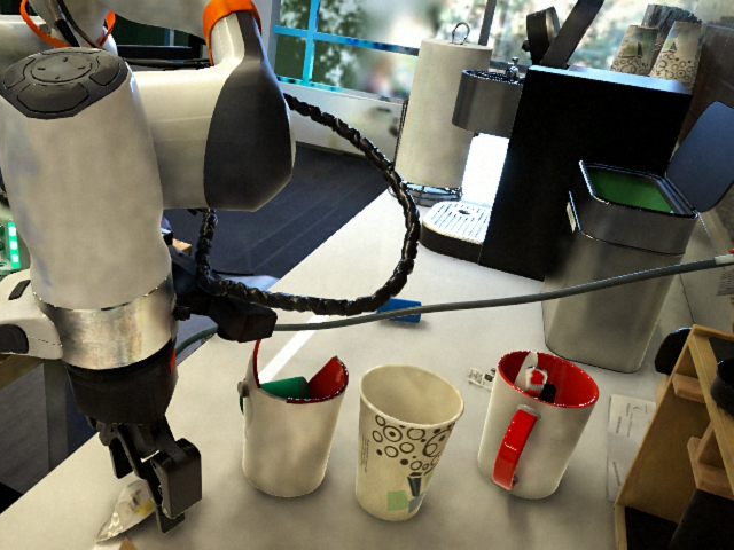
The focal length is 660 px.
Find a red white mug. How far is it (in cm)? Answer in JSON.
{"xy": [298, 454], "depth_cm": 55.6}
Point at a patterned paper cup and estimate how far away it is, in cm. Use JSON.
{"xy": [397, 415], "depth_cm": 60.0}
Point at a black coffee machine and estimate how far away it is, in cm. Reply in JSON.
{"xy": [528, 224], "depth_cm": 106.6}
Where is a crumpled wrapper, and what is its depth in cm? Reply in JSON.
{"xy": [135, 505], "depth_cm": 52.5}
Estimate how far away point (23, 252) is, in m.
1.049
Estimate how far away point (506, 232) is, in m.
1.085
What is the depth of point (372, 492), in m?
0.561
